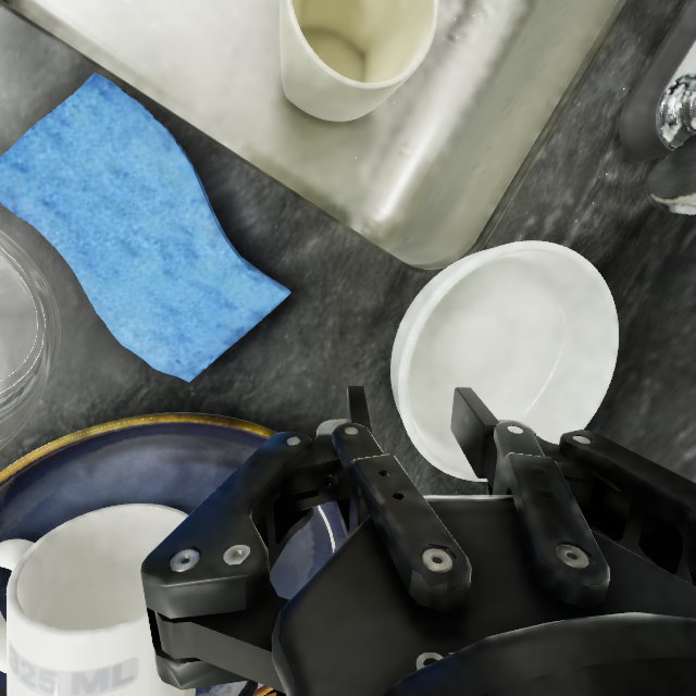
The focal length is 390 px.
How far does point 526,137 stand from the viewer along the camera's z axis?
0.254 m

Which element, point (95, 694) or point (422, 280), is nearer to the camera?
point (95, 694)

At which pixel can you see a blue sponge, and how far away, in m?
(90,166), 0.161 m

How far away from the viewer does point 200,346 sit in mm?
191

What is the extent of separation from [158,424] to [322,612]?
158mm

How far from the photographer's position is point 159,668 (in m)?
0.078

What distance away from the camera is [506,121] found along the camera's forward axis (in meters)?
0.288

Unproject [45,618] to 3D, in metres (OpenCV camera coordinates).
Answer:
(-0.152, 0.136, 0.196)

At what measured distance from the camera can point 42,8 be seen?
26.8 centimetres

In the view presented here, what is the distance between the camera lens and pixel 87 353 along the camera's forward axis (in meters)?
0.202

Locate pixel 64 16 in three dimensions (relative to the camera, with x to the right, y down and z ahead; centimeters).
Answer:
(-19.8, -23.1, 27.2)

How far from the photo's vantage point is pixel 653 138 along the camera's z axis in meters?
0.234

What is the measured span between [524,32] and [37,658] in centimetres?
49.8

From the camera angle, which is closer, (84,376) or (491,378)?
(84,376)

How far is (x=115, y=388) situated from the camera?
211mm

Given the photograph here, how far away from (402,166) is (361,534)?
34.3cm

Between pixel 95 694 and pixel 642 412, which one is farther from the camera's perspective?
pixel 642 412

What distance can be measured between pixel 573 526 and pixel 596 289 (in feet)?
0.585
